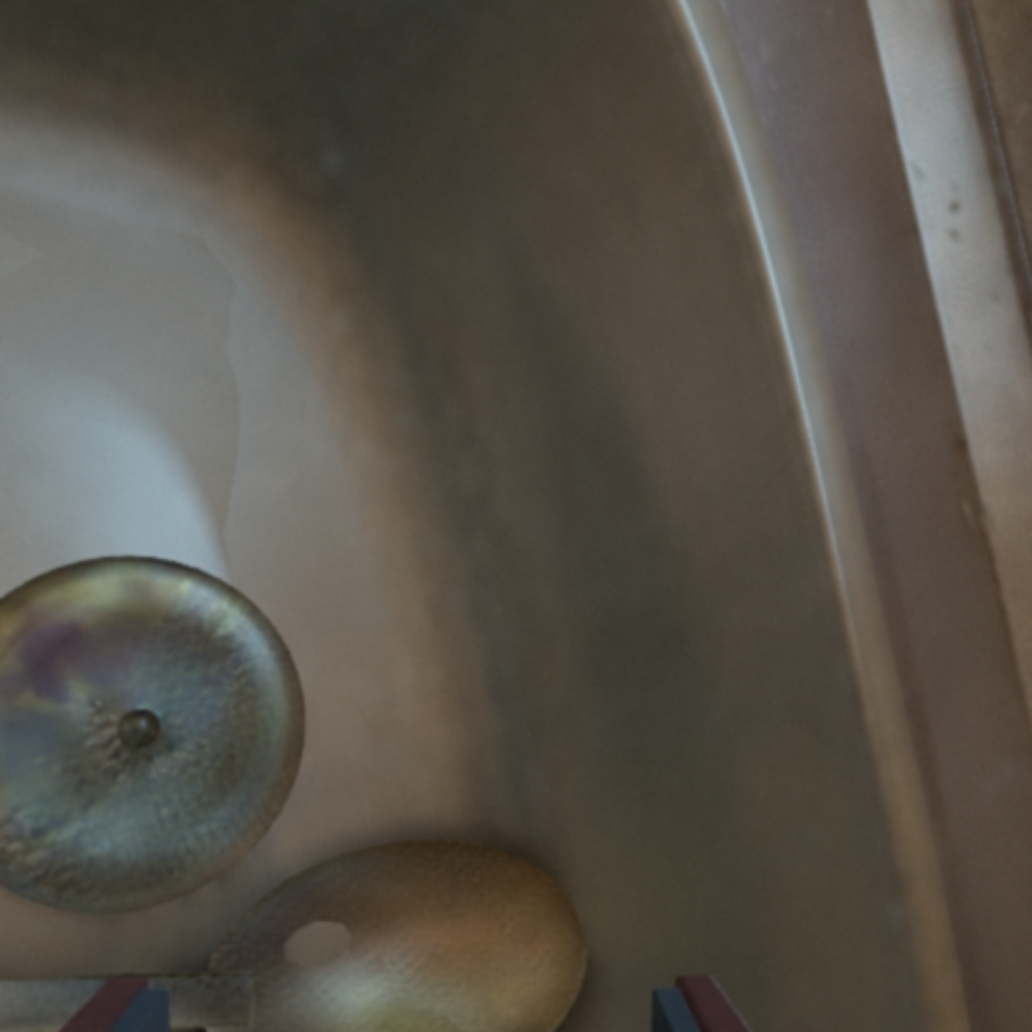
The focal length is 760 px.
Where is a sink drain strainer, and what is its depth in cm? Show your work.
Position in the image: (138, 680)
Endpoints: (113, 556), (113, 913)
Size in pixels = 913 − 556 = 357 px
True size ≈ 8.4 cm
Distance from the camera = focal length × true size / size in pixels = 760 × 8.4 / 357 = 17.9 cm
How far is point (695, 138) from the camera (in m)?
0.158
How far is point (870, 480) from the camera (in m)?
0.159
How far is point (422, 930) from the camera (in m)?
0.214
